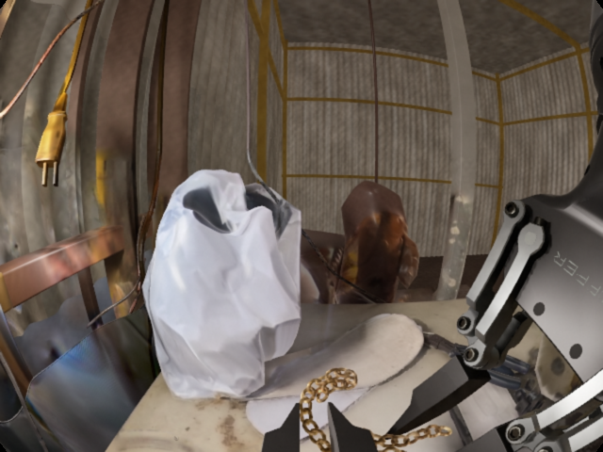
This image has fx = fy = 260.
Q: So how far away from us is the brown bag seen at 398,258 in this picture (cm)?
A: 49 centimeters
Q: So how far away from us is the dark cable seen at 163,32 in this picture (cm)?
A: 22 centimeters
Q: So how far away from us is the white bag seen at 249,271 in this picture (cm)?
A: 19 centimeters
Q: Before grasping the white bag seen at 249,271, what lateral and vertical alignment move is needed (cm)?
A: Left 5 centimeters and up 6 centimeters
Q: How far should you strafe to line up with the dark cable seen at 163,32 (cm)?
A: Left 18 centimeters
